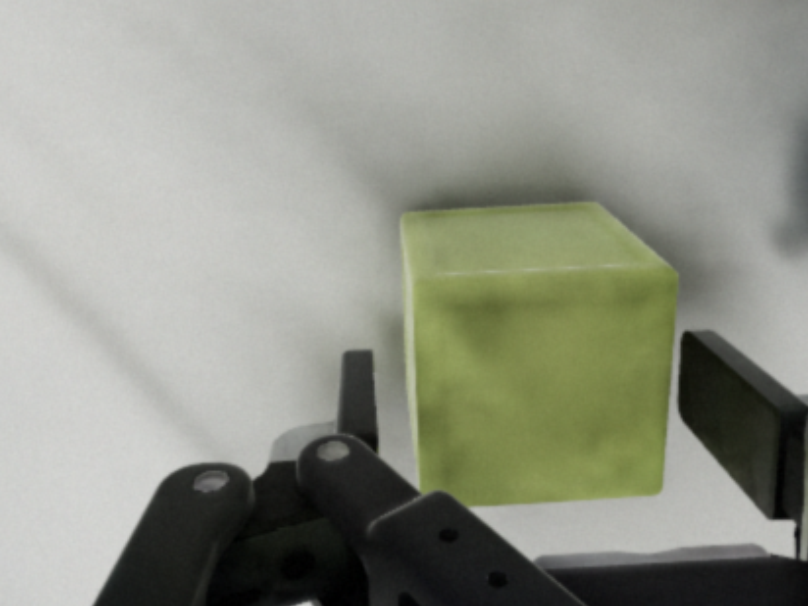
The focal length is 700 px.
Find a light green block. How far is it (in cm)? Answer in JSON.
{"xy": [489, 401], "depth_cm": 15.0}
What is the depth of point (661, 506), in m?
0.22
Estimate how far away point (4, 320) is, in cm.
20.1
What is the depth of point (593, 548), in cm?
22.7
